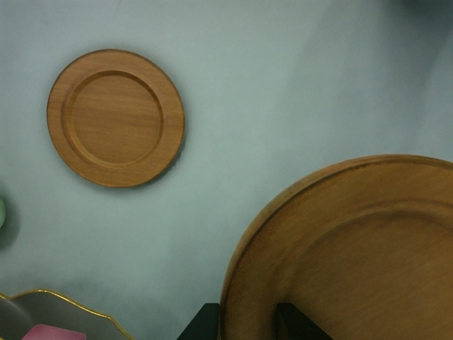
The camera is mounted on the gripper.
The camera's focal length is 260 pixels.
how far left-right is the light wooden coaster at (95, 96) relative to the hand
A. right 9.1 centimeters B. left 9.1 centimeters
B

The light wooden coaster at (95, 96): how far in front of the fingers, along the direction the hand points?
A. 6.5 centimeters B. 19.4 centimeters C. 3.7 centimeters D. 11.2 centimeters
D

